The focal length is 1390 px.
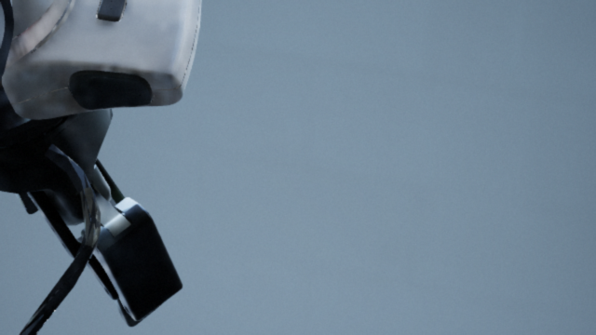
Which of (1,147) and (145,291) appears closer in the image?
(1,147)

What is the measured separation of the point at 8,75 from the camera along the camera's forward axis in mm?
524

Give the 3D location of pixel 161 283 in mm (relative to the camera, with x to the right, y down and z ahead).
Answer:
(-62, 52, 628)

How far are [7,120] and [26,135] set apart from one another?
1.8 centimetres

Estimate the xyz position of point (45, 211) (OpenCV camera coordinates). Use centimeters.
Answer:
(-11.5, 2.0, 62.9)

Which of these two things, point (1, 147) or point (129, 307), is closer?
point (1, 147)

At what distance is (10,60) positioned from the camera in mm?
522

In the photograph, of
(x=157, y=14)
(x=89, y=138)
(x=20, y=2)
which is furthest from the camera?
(x=89, y=138)

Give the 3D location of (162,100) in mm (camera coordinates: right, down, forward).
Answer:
(-53, -26, 542)

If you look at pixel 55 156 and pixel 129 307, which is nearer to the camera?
pixel 55 156

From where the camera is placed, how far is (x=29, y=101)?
53.7 centimetres

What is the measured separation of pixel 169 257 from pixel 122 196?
0.136 feet

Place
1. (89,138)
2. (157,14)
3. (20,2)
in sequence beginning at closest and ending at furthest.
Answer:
(20,2)
(157,14)
(89,138)

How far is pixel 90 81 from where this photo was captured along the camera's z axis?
21.02 inches

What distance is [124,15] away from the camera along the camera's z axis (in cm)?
53.9

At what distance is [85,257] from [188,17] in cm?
10.2

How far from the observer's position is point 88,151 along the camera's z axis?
59.9cm

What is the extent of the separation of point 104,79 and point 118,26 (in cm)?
2.2

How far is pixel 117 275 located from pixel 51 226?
0.050m

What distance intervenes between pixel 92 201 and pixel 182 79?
59 millimetres

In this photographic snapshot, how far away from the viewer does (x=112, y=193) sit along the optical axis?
2.103 feet

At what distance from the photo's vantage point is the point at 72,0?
1.759 feet

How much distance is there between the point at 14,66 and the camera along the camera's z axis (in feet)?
1.715
